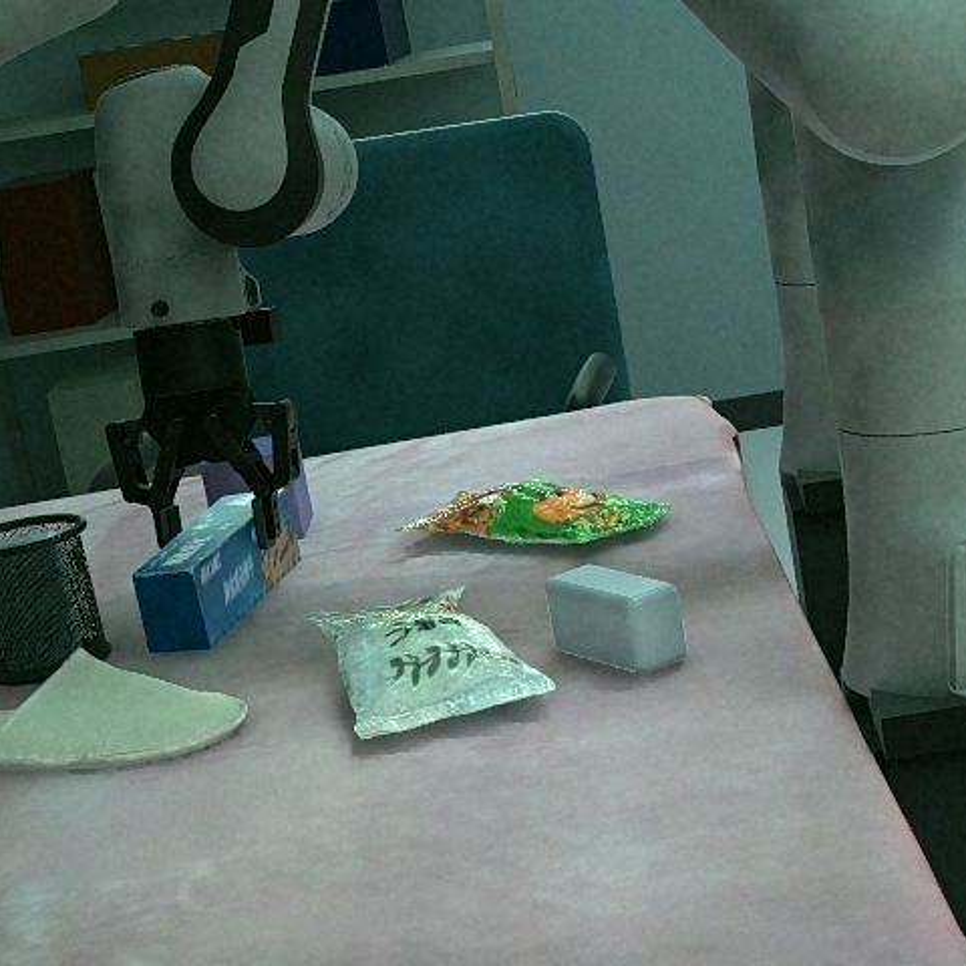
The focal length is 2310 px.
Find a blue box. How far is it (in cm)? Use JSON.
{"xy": [220, 582], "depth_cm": 158.8}
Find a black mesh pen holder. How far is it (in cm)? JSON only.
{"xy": [9, 679], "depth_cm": 154.4}
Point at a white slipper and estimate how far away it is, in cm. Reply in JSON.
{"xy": [121, 727], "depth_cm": 136.3}
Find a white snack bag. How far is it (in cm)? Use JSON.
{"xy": [437, 659], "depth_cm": 134.8}
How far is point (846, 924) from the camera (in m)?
0.994
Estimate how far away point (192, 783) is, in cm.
130.0
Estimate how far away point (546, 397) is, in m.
2.699
